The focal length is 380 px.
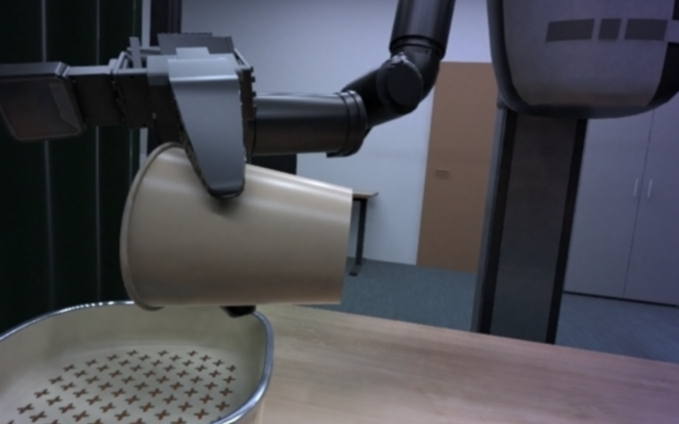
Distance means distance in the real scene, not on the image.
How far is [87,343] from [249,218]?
182 mm

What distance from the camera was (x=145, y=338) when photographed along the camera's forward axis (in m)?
0.256

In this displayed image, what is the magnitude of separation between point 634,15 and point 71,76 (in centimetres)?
59.8

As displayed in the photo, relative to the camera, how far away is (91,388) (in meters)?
0.204

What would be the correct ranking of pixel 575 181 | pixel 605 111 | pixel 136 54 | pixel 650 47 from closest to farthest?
pixel 136 54 < pixel 650 47 < pixel 605 111 < pixel 575 181

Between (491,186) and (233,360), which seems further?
(491,186)

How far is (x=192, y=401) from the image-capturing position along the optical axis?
20.0 centimetres

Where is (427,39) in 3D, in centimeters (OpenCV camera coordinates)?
(12.3, -24.1, 52.4)

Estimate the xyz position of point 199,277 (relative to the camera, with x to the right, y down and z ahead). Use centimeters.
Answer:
(-5.3, 2.5, 14.1)

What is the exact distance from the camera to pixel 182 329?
261mm

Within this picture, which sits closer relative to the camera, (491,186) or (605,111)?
(605,111)

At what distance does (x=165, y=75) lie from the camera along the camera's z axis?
218 mm

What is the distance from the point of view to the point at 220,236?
0.453ft

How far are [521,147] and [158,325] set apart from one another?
0.689 m

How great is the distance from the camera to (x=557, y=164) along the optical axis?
0.708 metres

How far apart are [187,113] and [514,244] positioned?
28.47 inches

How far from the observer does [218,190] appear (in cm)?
13.4

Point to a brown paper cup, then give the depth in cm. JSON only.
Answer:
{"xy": [290, 226], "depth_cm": 14.2}
